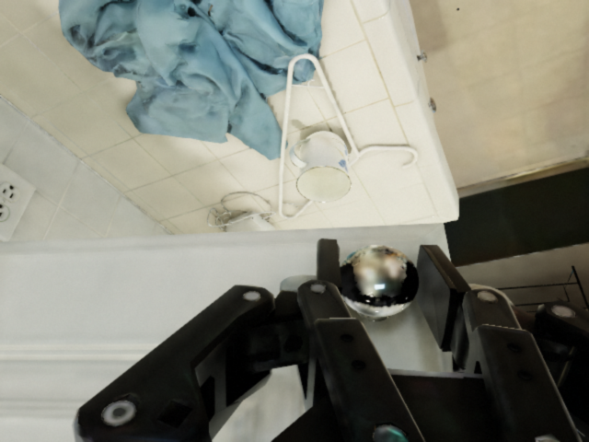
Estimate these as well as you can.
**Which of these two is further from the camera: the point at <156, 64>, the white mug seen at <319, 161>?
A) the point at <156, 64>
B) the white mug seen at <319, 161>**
B

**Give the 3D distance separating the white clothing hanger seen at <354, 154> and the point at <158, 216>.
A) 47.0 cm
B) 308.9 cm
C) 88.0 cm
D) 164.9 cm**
A

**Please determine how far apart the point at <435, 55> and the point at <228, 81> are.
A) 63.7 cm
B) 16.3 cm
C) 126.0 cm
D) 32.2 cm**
C

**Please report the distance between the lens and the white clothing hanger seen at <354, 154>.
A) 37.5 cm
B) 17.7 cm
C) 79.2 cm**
C

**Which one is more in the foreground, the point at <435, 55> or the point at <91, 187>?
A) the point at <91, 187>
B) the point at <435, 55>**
A

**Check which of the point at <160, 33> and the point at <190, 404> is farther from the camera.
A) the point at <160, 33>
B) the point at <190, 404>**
A

